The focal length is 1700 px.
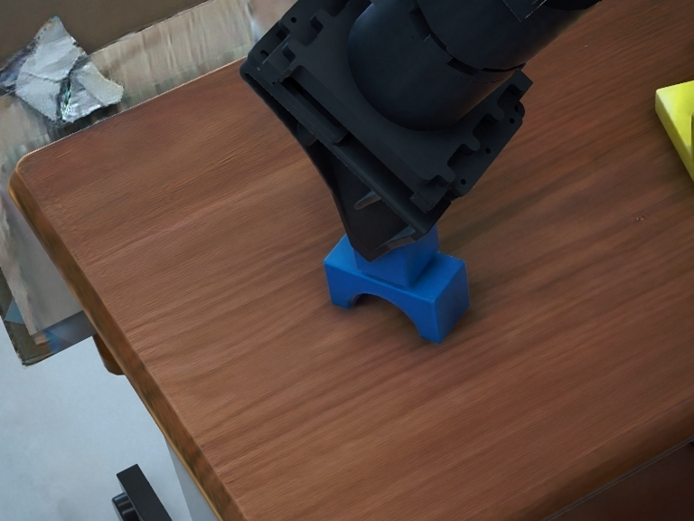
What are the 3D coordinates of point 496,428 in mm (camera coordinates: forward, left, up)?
(736, -65, -73)

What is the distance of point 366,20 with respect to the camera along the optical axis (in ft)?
2.138

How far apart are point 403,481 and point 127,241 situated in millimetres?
211

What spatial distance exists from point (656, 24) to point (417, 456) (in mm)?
312

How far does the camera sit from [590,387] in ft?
2.446

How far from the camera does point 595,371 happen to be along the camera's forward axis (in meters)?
0.752

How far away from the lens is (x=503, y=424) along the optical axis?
737 millimetres

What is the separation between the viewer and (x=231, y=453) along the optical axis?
745mm

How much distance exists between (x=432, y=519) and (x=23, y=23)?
365 millimetres

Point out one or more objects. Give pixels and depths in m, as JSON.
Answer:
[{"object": "crumpled wrapper", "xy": [29, 69], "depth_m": 0.905}]

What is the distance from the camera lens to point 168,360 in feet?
2.589

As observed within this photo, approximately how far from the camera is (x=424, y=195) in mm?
664

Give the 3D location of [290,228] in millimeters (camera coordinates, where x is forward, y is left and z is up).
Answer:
(841, 28, 16)

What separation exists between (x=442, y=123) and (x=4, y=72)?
12.91 inches

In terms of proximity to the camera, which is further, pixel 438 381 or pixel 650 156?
pixel 650 156

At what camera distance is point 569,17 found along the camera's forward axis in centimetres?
58.8

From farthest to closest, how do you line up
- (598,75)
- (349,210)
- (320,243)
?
(598,75)
(320,243)
(349,210)

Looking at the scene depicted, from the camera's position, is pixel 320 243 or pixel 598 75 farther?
pixel 598 75
